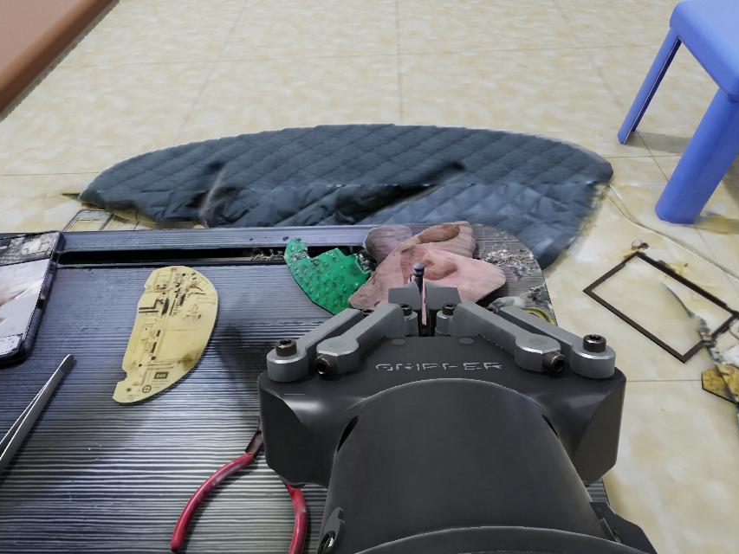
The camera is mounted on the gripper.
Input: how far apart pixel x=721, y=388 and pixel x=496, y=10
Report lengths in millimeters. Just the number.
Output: 1294
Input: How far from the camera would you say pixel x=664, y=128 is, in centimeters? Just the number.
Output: 100.8
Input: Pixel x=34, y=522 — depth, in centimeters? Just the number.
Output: 30.8
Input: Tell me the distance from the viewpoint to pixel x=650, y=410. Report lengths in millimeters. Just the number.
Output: 601
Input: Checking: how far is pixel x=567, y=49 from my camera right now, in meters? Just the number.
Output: 1.272
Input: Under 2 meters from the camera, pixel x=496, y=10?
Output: yes
